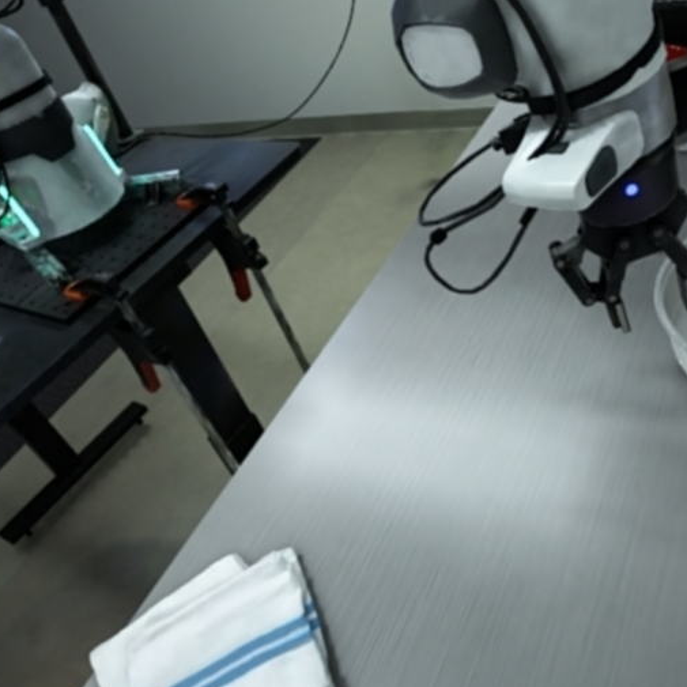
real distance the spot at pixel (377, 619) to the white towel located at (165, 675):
0.166 metres
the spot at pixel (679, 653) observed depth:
0.432 metres
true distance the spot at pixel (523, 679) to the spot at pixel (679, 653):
0.105 metres
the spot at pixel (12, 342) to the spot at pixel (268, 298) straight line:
0.342 metres
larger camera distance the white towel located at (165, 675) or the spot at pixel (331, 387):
the spot at pixel (331, 387)
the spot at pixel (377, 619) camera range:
0.520 metres
